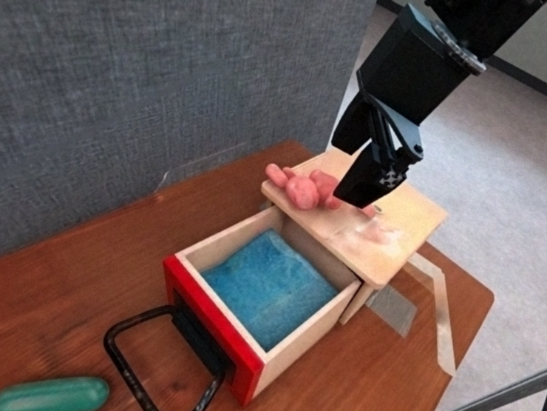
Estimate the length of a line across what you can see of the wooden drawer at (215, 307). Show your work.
Actual size: about 13.6 cm
Opposite edges: (170, 257), (277, 376)
Size in pixels = sqrt((277 - 170)^2 + (376 - 257)^2) = 160 px
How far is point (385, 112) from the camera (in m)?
0.193
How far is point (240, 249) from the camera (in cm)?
33.2
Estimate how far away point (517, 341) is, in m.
1.309
